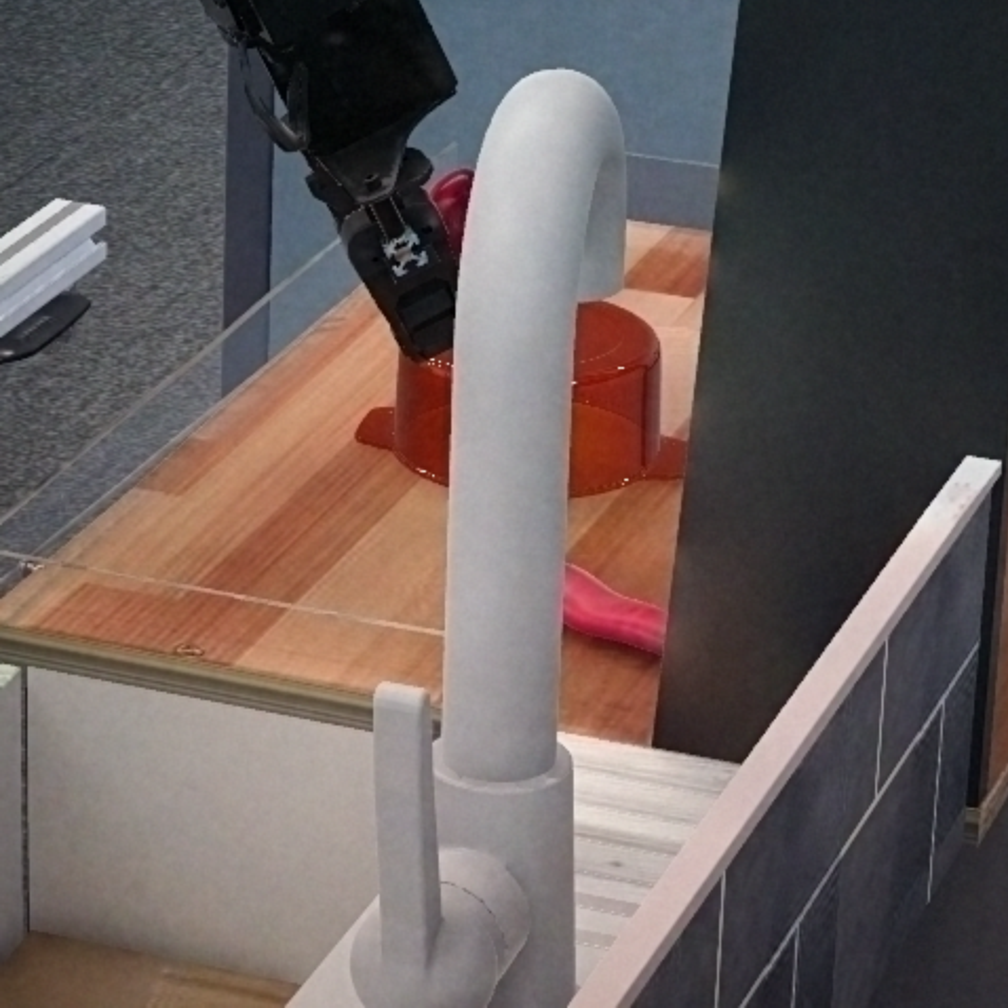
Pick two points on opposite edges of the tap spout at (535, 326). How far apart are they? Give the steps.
Real span: about 16.1 cm
Endpoints: (485, 779), (564, 69)
Span in the image = sqrt((564 - 485)^2 + (779 - 69)^2) = 714 px
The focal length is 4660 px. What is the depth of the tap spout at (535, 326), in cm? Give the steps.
Distance from the camera = focal length * real span / span in the image = 4660 * 16.1 / 714 = 105.1 cm
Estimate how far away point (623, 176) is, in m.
1.086
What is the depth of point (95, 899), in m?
1.317
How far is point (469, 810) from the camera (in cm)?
105.7
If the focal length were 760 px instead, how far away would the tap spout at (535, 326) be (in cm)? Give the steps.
Distance from the camera = focal length * real span / span in the image = 760 * 16.1 / 714 = 17.1 cm
